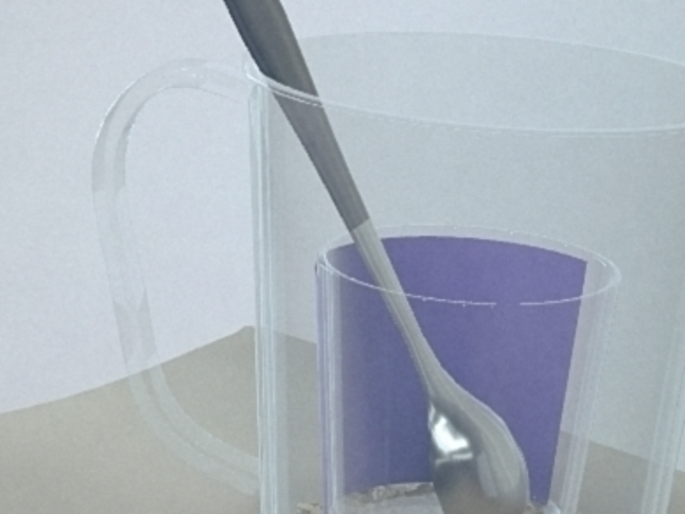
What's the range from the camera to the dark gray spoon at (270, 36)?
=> The camera is 20.0in from the dark gray spoon at (270, 36).
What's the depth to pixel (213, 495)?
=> Roughly 23.7in from the viewpoint.
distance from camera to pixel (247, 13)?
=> About 19.9in from the camera.
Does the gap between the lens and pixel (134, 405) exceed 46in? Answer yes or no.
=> No
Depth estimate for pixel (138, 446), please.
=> It's about 25.1in away.
